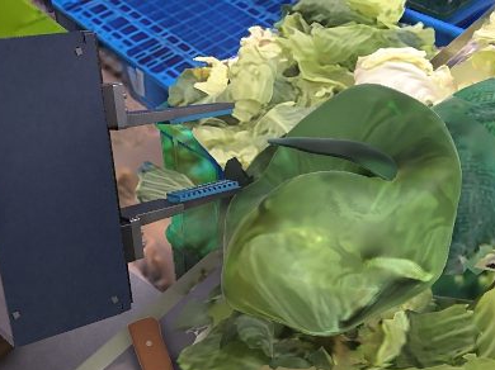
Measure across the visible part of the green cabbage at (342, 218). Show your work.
Real size: about 18.2 cm
Edges: (304, 333), (386, 86)
Apparent size = sqrt((386 - 304)^2 + (333 - 86)^2) = 260 px
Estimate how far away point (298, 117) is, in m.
0.975
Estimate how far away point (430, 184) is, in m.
0.405
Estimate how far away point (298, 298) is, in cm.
41.8
